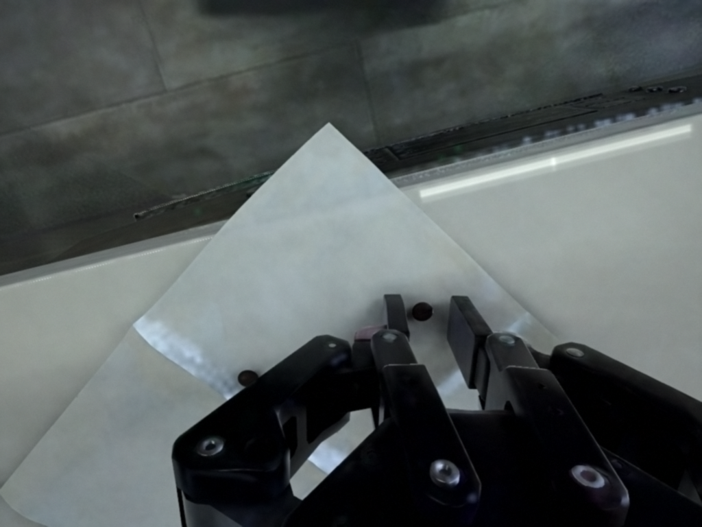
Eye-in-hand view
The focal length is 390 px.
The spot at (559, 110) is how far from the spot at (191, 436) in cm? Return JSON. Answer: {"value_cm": 27.3}
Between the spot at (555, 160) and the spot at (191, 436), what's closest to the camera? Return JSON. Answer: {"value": "spot at (191, 436)"}
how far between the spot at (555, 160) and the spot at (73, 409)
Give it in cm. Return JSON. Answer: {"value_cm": 24.4}
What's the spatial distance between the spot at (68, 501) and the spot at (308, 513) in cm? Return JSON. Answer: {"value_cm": 20.1}
